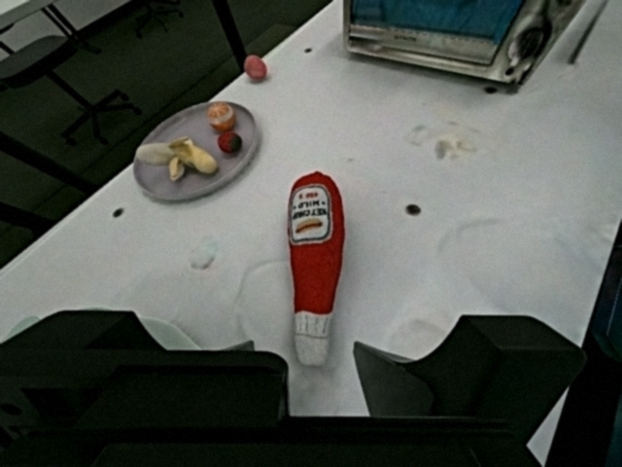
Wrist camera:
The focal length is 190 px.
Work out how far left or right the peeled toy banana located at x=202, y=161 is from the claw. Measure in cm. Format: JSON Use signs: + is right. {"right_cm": -18.8}
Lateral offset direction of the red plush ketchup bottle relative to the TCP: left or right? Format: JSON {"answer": "right"}
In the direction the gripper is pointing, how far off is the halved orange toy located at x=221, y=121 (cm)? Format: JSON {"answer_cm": 35.2}
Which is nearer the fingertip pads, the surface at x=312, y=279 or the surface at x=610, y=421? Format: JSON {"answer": "surface at x=312, y=279"}
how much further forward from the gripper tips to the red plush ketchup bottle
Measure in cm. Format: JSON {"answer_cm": 7.6}
